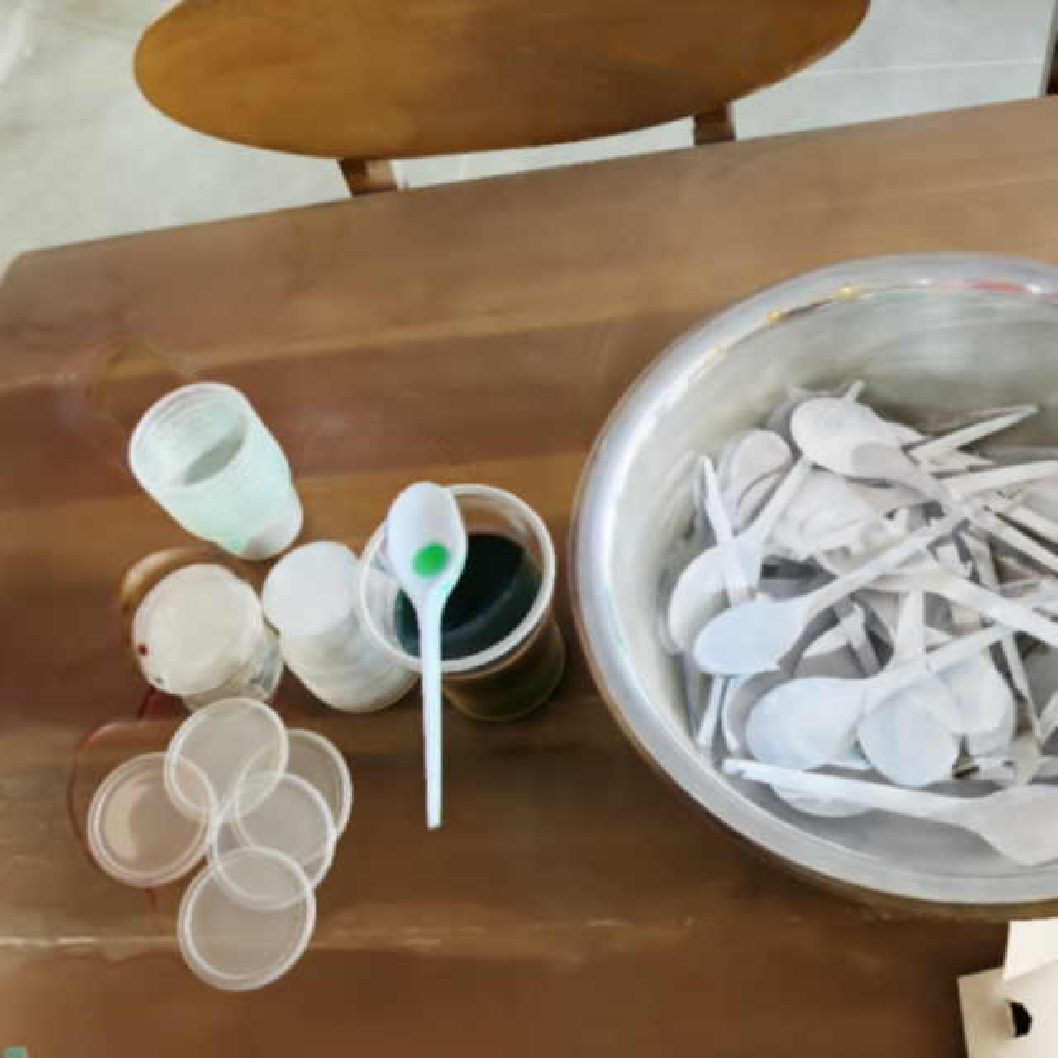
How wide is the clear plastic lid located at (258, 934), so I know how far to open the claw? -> 2.8 inches
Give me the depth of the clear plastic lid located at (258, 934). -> 23.2 inches
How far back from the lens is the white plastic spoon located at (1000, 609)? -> 21.3 inches
